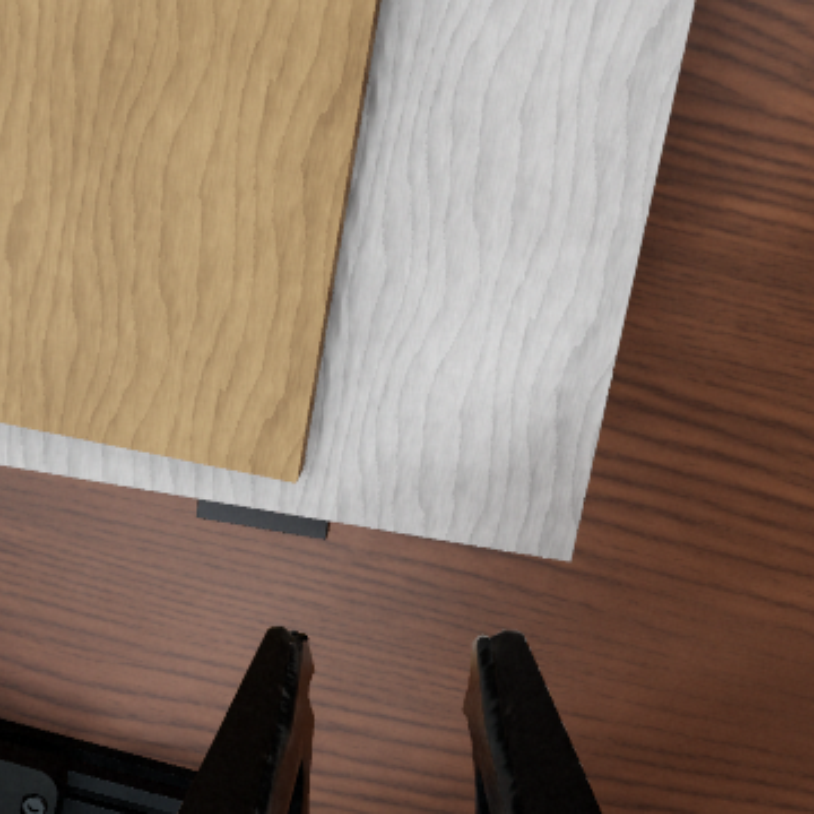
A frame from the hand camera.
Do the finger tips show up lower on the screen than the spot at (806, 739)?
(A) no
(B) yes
A
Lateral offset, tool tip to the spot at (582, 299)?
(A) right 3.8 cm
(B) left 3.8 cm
A
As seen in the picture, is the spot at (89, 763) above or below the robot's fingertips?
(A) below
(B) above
A
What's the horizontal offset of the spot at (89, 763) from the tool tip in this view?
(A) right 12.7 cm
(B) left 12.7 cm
B
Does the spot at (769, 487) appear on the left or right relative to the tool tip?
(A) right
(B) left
A
